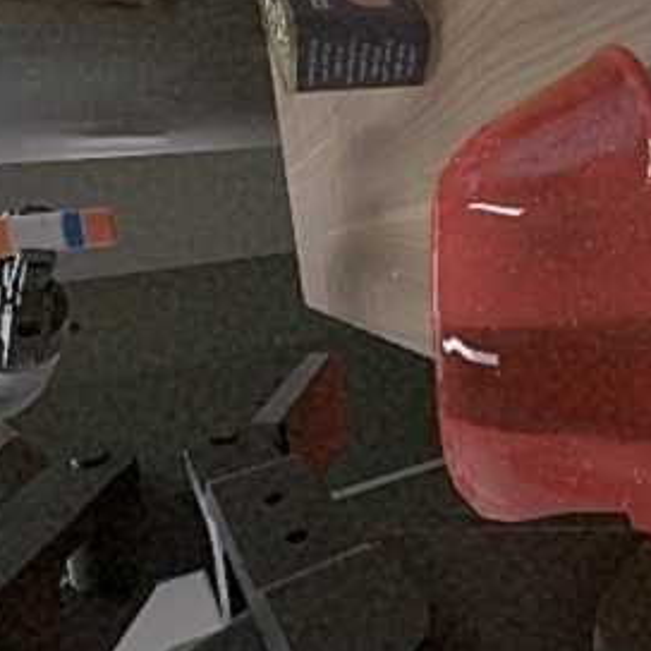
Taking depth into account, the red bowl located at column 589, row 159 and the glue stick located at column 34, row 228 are 17 inches apart.
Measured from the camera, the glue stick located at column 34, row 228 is 19 inches away.
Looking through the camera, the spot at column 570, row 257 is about 5 inches away.
